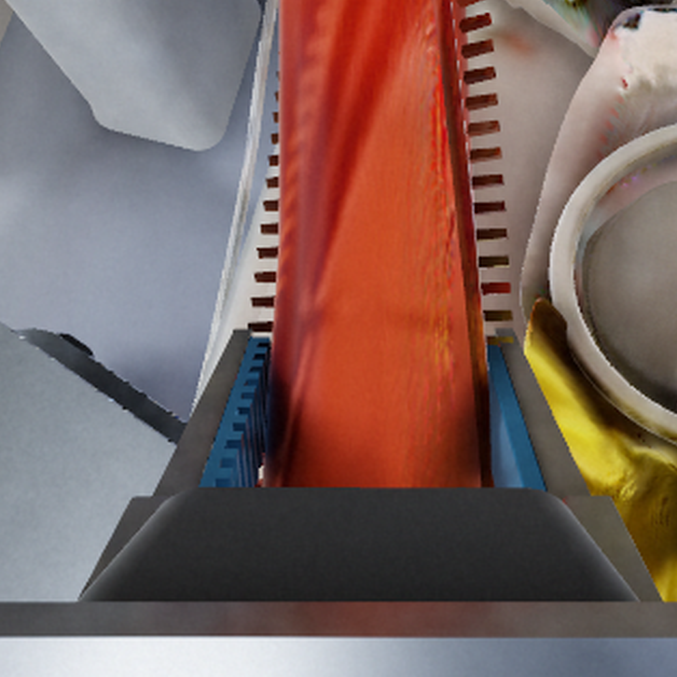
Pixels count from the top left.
What distance is the surface at (270, 216) from the camera at? Answer in a sentence. -> In camera coordinates, the surface at (270, 216) has a depth of 20.9 centimetres.
Distance, the surface at (509, 350) to the surface at (371, 210)? Answer in a sentence. -> The surface at (371, 210) lies at a distance from the surface at (509, 350) of about 3.7 centimetres.
How far does the surface at (356, 167) lie from the point of view of this shot? Answer in a sentence. -> Seen from the camera, the surface at (356, 167) lies at a depth of 11.0 centimetres.
Estimate the true distance between the surface at (572, 134) and the surface at (356, 167). Answer in a sentence. -> Going straight from the surface at (572, 134) to the surface at (356, 167) covers 10.7 centimetres.
From where this photo was taken, how far away is the surface at (509, 350)? Answer in a sentence. -> The surface at (509, 350) has a depth from the camera of 12.0 centimetres.
Is it the surface at (615, 201) or the surface at (371, 210) that's closer to the camera? Answer in a sentence. -> Weighing the surface at (615, 201) against the surface at (371, 210) for camera distance, the nearer is the surface at (371, 210).
Distance of the surface at (572, 134) from the lens? Answer in a sentence. -> From the lens, the surface at (572, 134) is about 18.7 centimetres away.
